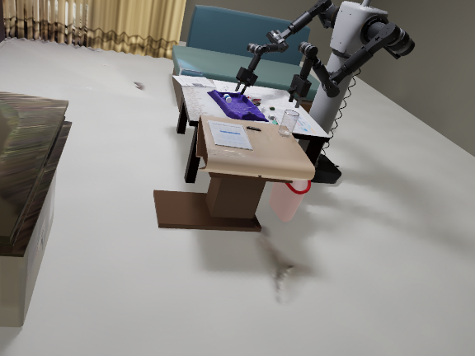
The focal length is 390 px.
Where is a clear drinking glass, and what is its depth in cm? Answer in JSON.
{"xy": [289, 114], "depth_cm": 204.1}
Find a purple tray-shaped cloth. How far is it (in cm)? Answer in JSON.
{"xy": [237, 105], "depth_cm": 253.4}
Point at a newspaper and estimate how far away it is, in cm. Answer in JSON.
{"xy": [229, 133], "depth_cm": 200.6}
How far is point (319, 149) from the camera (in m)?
2.431
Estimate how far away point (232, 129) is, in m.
2.050
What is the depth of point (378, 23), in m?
2.209
